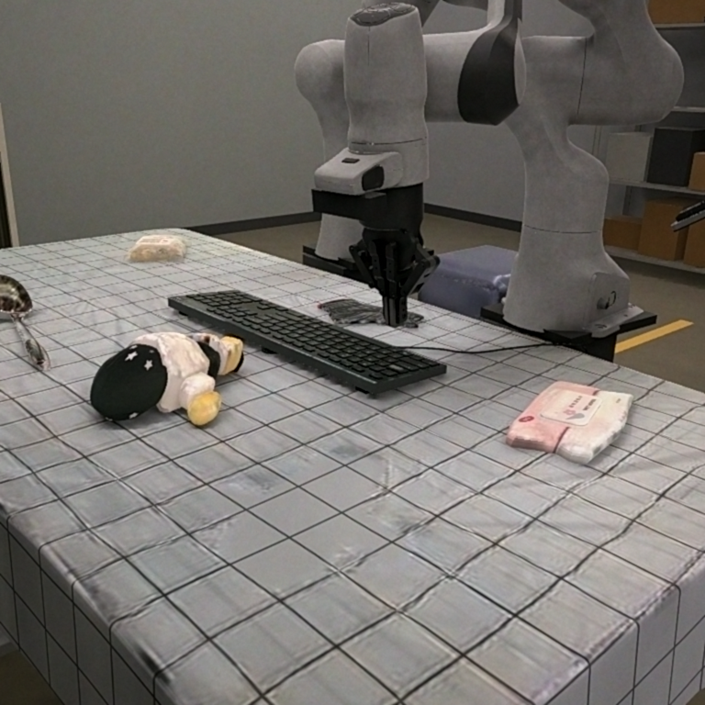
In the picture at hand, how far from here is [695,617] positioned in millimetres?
593

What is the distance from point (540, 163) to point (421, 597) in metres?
0.675

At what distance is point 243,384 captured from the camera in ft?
2.931

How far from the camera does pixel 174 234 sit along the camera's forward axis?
5.460ft

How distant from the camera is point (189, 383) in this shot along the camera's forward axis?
814 millimetres

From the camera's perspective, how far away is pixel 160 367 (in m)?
0.806

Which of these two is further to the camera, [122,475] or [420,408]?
[420,408]

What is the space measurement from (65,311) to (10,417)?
0.369 m

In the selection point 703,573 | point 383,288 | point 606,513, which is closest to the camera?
point 703,573

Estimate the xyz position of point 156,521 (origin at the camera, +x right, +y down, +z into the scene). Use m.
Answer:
(-0.160, 0.138, 0.621)

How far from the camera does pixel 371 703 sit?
44.9 centimetres

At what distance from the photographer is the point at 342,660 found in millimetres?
481

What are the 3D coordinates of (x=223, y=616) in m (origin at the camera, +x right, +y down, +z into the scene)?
(-0.087, 0.179, 0.517)

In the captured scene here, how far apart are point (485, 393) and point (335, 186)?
11.56 inches

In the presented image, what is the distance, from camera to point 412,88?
782 millimetres

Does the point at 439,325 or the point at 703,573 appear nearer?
the point at 703,573

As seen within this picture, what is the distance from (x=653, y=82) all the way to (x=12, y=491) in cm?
86.4
